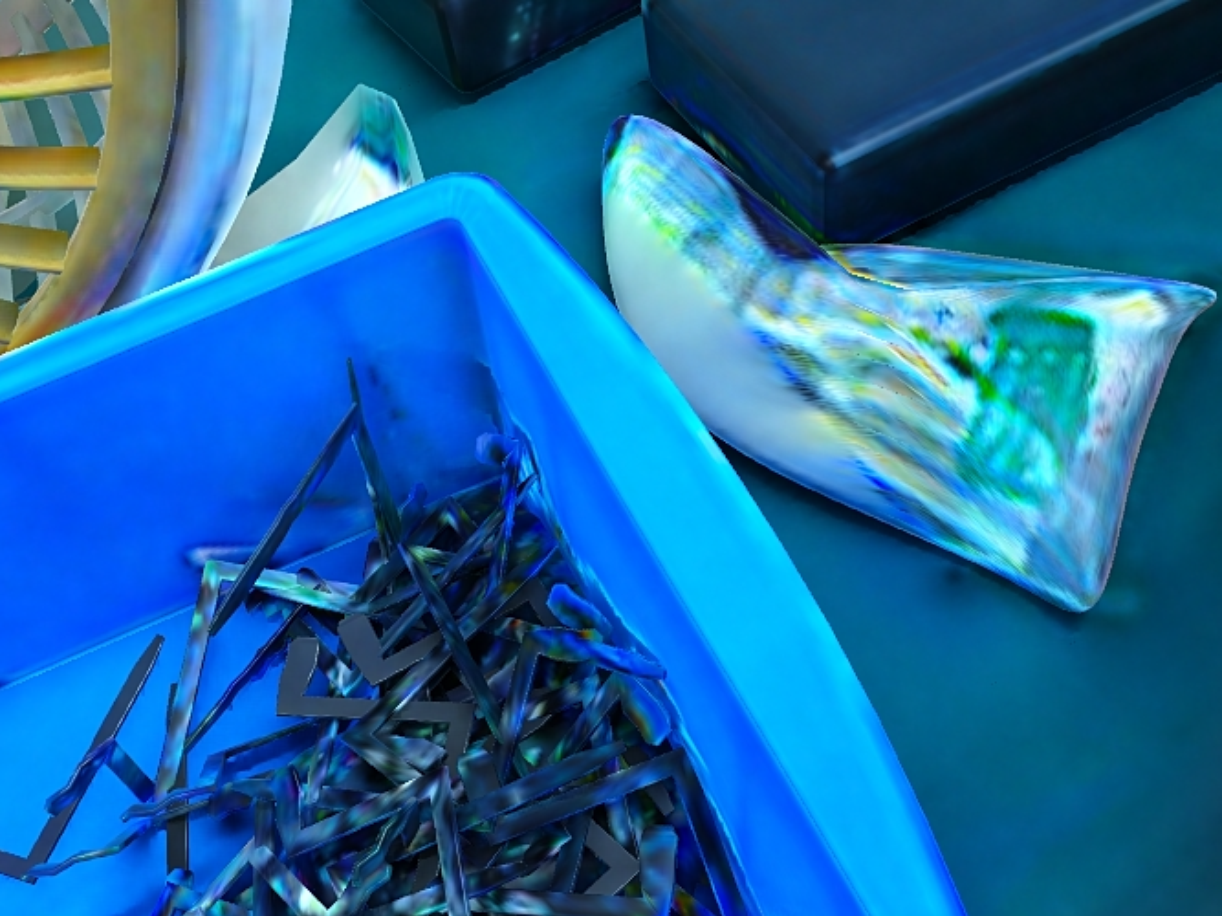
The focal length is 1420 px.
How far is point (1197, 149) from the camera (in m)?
0.278
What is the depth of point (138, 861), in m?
0.209
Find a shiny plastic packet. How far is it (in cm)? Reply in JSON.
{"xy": [1045, 394], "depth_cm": 22.7}
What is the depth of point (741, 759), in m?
0.161
